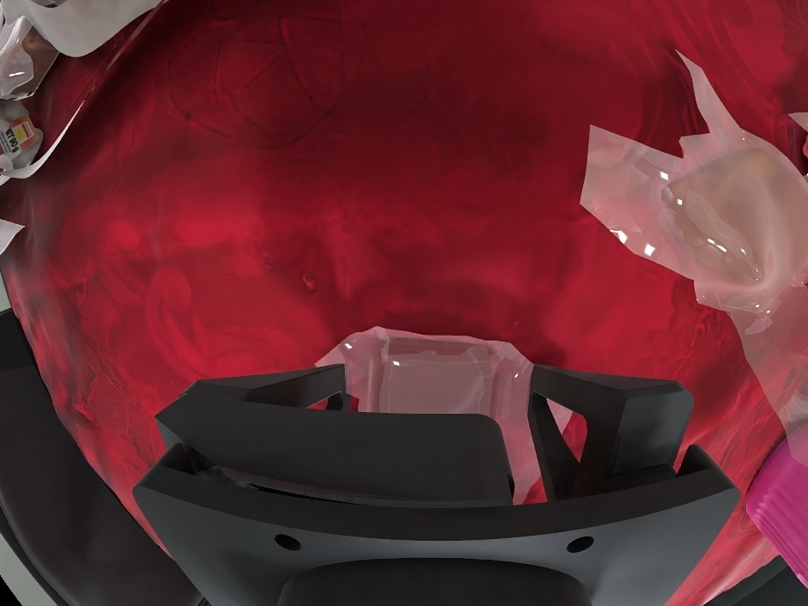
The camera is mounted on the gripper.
To center the spot at pixel (212, 372) on the tool axis, the gripper moves 11cm left and 1cm down.
To center the spot at pixel (64, 373) on the tool axis, the gripper moves 28cm left and 3cm down.
To center the spot at pixel (446, 27) on the tool axis, the gripper moves 0cm right and 14cm up.
The axial distance from the jaws to the spot at pixel (64, 373) is 1cm.
The approach depth from the fingertips to the spot at pixel (446, 27) is about 1cm.
